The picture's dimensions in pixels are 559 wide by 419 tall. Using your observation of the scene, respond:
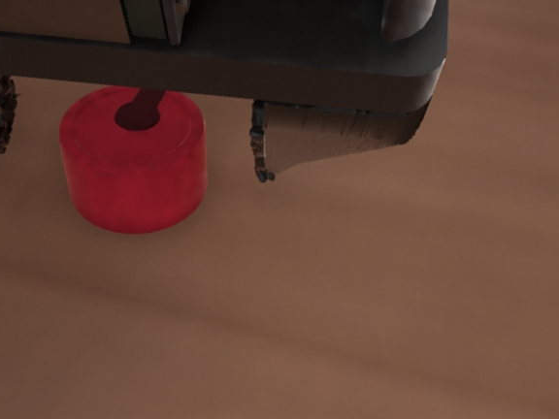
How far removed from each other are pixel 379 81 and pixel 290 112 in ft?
0.042

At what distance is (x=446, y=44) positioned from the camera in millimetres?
86

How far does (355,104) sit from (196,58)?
19mm

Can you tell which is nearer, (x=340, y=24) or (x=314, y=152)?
(x=340, y=24)

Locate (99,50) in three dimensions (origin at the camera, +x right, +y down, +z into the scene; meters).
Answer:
(-0.020, -0.018, 0.086)

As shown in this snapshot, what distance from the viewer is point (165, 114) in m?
0.173

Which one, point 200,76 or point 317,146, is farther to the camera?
point 317,146

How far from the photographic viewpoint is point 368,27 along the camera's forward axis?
3.43 inches

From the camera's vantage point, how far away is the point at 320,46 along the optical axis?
86 mm

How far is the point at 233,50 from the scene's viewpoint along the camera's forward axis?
86mm

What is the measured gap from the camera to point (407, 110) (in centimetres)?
9.1

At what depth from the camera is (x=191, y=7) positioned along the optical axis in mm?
88

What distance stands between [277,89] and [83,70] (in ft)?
0.075

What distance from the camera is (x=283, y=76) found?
0.286 ft

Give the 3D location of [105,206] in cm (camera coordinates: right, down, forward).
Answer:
(-3.7, -0.1, 16.6)

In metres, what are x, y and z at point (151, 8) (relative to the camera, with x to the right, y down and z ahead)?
(-0.013, -0.021, 0.080)

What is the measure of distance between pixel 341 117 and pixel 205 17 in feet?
0.066

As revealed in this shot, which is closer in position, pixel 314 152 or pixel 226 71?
pixel 226 71

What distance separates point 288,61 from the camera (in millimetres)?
85

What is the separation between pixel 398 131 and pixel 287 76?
0.69 inches

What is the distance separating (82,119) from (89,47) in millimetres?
87
